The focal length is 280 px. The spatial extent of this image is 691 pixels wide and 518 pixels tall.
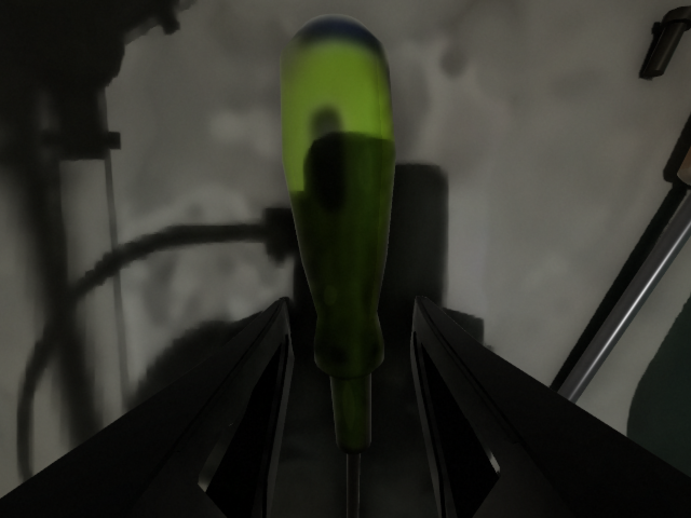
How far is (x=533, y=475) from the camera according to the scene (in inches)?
1.48

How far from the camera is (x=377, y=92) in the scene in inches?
2.64

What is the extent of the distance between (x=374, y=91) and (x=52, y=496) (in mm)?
87

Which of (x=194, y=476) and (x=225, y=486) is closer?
(x=194, y=476)

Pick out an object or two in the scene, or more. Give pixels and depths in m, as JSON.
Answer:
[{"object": "green screwdriver", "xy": [343, 233], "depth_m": 0.072}]

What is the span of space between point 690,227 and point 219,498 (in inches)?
6.21

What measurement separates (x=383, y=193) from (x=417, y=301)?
0.132 ft

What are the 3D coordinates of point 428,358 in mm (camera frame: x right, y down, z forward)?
(27, 32, 90)

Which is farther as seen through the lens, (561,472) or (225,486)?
(225,486)

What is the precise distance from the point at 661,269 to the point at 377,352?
96 mm

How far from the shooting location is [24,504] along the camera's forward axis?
0.035 meters

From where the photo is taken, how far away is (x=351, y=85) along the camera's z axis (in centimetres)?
6.4

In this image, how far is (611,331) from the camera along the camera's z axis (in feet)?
0.307

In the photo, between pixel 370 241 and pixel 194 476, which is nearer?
pixel 194 476

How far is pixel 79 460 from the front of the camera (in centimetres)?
4.1

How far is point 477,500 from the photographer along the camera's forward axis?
0.069 metres

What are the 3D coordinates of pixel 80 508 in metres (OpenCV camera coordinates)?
(-0.031, 0.030, 0.034)

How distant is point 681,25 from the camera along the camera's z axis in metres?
0.081
